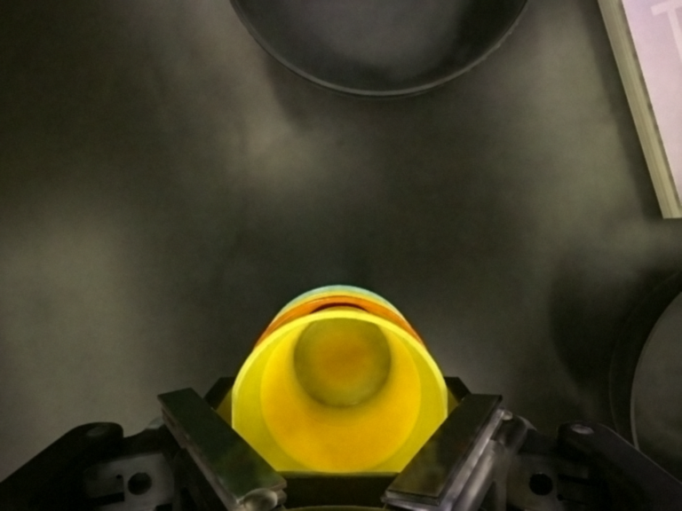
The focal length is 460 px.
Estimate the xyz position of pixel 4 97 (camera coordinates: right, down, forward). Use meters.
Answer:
(-0.220, -0.104, 0.302)

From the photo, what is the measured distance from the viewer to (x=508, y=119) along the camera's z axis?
30.2cm

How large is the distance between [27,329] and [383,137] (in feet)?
0.89

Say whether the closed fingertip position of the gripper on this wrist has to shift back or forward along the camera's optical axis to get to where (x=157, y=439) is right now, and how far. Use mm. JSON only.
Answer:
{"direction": "back", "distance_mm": 58}

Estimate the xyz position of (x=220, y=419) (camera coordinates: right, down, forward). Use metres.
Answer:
(-0.028, 0.038, 0.107)

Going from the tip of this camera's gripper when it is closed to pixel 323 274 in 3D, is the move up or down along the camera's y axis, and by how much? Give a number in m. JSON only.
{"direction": "up", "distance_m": 0.042}

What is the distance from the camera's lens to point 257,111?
0.30 metres

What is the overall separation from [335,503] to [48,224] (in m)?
0.30

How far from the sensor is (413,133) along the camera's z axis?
30.3cm

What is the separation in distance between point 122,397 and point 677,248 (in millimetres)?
384

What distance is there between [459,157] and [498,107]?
4.1 centimetres

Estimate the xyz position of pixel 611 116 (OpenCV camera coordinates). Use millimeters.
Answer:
(177, -91, 302)

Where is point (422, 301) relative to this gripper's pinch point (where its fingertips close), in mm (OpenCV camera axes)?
(55, -24, 129)

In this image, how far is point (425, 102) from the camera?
0.30 meters

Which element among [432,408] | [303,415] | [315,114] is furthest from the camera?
[315,114]

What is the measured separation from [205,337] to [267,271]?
0.200 feet

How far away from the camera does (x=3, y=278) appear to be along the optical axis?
1.010 ft

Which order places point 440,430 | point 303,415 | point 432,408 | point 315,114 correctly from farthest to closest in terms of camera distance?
point 315,114, point 303,415, point 432,408, point 440,430

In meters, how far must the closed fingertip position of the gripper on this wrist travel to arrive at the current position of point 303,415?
0.05

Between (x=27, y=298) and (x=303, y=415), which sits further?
(x=27, y=298)

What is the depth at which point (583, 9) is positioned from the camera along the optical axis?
0.980 ft

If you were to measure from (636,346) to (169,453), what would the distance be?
0.24m

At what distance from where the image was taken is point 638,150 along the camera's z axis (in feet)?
0.99

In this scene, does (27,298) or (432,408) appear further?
(27,298)

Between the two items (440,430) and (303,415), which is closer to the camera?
(440,430)

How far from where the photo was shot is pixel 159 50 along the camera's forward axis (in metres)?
0.30

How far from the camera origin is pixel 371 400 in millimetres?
237
